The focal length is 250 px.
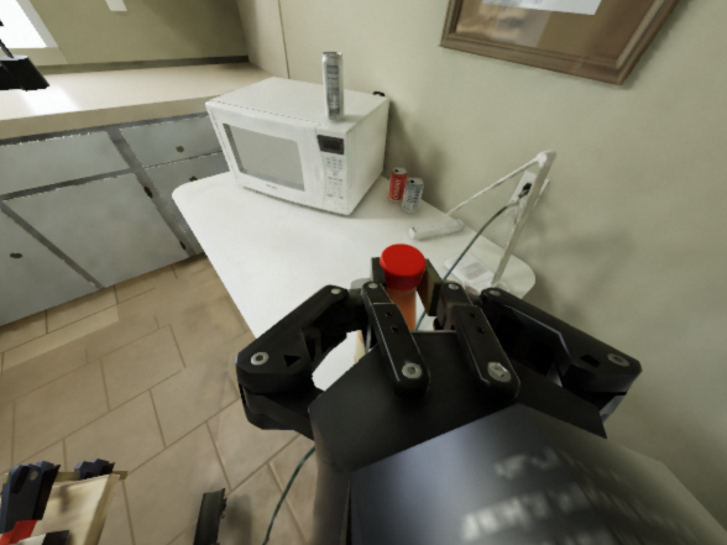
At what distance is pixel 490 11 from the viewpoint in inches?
23.68

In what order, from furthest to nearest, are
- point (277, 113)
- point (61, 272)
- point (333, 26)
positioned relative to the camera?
point (61, 272)
point (333, 26)
point (277, 113)

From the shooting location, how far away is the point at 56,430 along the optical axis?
1.092 meters

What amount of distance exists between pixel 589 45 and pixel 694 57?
0.167 metres

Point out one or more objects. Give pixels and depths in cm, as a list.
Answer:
- red can (399,172): 95.0 cm
- silver can (412,197): 92.7 cm
- desk lamp (479,274): 76.8 cm
- white microwave (283,126): 75.9 cm

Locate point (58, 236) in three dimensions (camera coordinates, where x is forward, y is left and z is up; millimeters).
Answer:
(1207, 1437, 174)

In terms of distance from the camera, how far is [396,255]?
15.4 cm

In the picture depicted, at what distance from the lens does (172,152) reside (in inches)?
49.26

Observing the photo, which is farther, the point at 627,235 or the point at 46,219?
the point at 46,219

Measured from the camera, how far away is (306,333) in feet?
0.314

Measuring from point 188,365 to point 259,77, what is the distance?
1606 mm

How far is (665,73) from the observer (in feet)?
1.498

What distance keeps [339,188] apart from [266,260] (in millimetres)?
338

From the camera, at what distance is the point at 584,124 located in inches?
22.56

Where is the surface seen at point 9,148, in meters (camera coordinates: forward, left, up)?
(0.951, 1.325, 0.467)

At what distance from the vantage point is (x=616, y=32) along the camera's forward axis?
47.4cm

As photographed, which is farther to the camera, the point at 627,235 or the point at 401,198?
the point at 401,198

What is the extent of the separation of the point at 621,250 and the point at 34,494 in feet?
4.097
